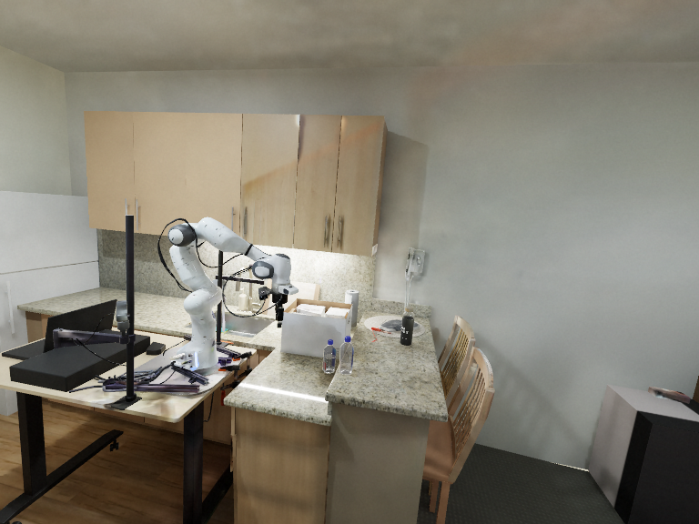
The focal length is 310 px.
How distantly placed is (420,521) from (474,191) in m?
2.111

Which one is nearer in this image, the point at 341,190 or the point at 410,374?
the point at 410,374

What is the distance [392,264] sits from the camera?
2401mm

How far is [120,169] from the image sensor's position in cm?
239.1

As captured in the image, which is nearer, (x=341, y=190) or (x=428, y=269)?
(x=341, y=190)

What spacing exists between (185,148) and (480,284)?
2.393m

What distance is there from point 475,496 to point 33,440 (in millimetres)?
2558

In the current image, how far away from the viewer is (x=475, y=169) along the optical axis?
2193 millimetres

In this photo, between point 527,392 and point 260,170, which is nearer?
point 260,170

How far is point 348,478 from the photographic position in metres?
1.381

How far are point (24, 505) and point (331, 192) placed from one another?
2383 millimetres

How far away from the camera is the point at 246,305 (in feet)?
8.504

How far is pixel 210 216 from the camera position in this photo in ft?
7.516

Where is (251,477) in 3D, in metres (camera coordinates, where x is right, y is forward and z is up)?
(-0.471, 1.482, -1.036)

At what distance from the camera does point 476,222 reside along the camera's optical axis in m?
2.239

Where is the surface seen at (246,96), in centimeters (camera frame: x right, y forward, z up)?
(-82.2, 245.3, 131.5)

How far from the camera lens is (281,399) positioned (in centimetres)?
142.0
